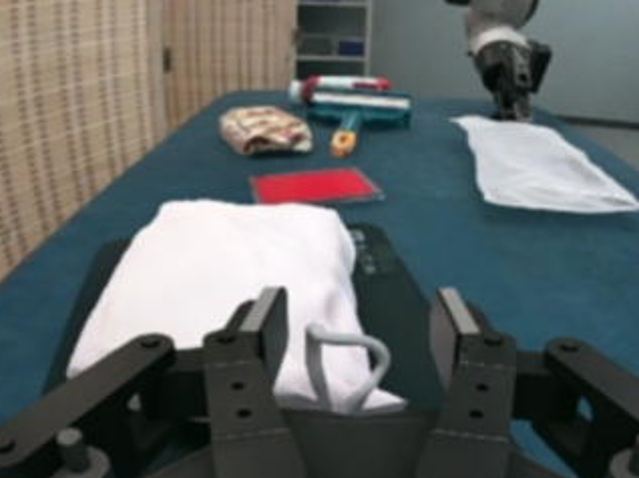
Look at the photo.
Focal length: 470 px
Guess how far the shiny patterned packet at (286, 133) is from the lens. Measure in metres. 0.599 m.
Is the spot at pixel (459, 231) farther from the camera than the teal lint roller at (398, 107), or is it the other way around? The teal lint roller at (398, 107).
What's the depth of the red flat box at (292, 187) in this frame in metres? 0.484 m.
